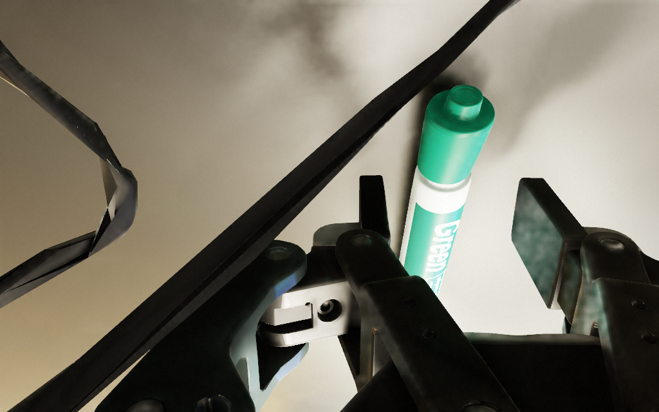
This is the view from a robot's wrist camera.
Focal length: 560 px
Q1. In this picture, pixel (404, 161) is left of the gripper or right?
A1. It's left for pixel (404, 161).

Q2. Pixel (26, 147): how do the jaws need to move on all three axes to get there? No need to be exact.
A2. You'd move 0.13 meters to the left, 0.01 meters up and 0.01 meters forward.

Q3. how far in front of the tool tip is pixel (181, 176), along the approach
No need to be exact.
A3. I'd say 0.02 meters.

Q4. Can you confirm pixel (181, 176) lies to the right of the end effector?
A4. no

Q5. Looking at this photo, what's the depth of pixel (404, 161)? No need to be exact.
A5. Around 0.18 meters.

